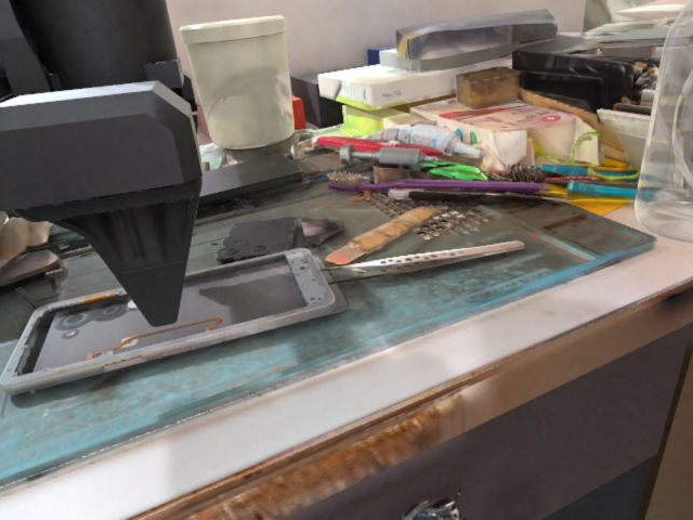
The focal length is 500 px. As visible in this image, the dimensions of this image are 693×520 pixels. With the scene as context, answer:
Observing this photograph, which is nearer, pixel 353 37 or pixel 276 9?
pixel 276 9

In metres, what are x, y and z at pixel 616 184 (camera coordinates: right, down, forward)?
(0.204, -0.057, 0.376)

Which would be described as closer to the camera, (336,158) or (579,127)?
(579,127)

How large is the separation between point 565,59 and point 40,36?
1.349 ft

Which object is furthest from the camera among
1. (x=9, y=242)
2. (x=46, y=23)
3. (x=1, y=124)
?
(x=9, y=242)

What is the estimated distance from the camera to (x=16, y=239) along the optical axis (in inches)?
14.08

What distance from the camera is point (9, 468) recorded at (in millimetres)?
200

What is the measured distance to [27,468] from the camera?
0.639 ft

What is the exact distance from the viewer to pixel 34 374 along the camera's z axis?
23.6cm

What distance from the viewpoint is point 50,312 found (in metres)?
0.296

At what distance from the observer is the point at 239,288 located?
0.299m

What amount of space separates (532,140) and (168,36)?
0.321m

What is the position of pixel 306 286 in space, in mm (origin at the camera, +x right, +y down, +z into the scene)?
(-22, 15, 280)

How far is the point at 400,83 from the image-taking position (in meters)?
0.507

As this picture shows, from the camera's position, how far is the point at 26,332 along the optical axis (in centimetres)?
27.0

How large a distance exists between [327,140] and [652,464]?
0.378 m

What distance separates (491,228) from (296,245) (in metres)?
0.136
